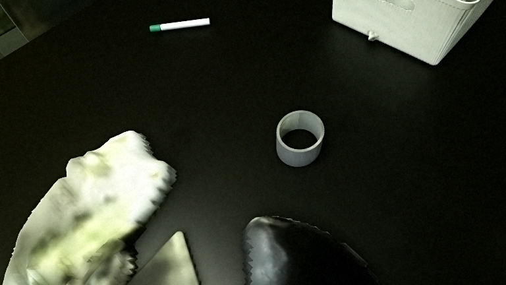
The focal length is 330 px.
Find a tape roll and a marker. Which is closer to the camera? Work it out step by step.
Tape roll: pixel (290, 157), depth ≈ 58.1 cm
Marker: pixel (165, 27), depth ≈ 84.1 cm
Compare the depths: 58.1 < 84.1
Closer to the camera: tape roll
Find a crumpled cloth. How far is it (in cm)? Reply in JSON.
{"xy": [53, 235], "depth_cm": 53.0}
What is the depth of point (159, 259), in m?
0.53
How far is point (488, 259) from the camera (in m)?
0.49
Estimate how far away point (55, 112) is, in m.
0.74
